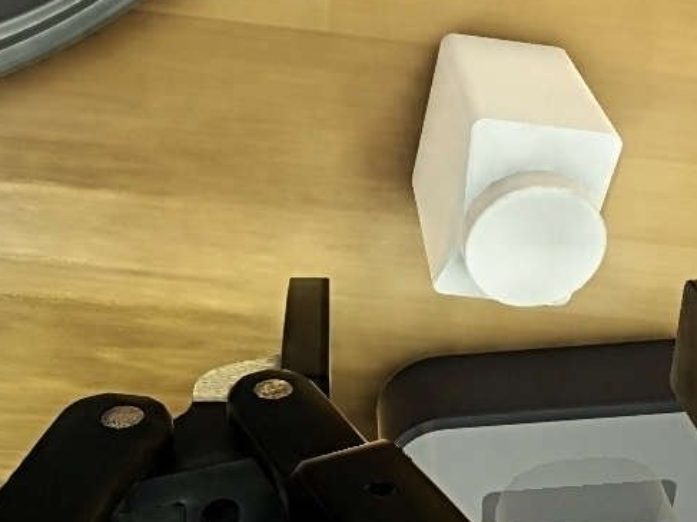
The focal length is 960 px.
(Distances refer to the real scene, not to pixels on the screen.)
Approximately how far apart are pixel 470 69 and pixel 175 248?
105 mm

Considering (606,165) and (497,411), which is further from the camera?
(497,411)

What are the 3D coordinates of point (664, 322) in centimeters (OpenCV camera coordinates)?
(10.0, 2.0, 30.5)

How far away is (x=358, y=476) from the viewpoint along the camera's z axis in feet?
0.320

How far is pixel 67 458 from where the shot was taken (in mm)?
108

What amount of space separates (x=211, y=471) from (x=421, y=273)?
0.589ft

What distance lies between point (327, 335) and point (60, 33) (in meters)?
0.130

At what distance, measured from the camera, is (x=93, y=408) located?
118 mm

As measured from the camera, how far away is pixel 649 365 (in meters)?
0.294

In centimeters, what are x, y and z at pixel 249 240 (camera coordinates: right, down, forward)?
(-2.9, -0.6, 28.2)

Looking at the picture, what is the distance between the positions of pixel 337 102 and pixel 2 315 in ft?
0.406

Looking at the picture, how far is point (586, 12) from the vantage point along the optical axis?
9.80 inches

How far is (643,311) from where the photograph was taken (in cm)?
30.2

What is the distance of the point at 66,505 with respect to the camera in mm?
100

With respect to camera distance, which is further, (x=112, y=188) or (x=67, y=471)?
(x=112, y=188)

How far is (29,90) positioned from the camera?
25.4 cm

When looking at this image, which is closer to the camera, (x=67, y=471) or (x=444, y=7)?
(x=67, y=471)
